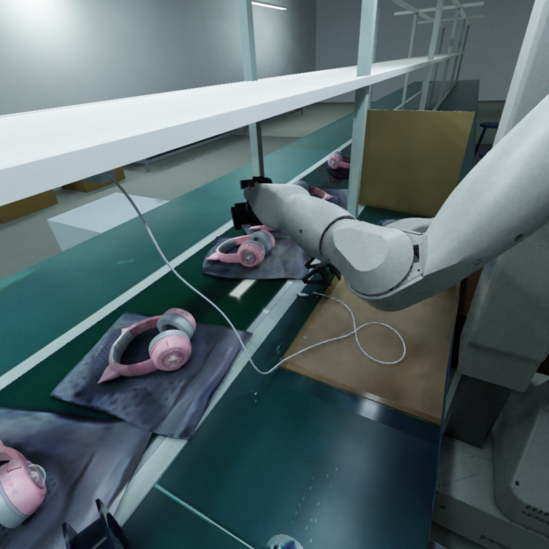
**I want the one farther from the camera, the pink headphones @ x=177, y=342 or the point at x=425, y=430.**
The pink headphones @ x=177, y=342 is more distant.

**How far away from the viewer does the point at x=108, y=297 sit?**
About 101.2 cm.

**Am I right that the point at x=354, y=262 is closer to the camera than the point at x=455, y=504, or not? Yes or no?**
yes

**Would you say the point at x=509, y=489 lies more than 200 cm from where the camera is? Yes or no?**
no

**Measure how much further back the point at x=511, y=83 is relative to the point at x=225, y=526.**
The point at x=511, y=83 sits 16.7 cm further back.

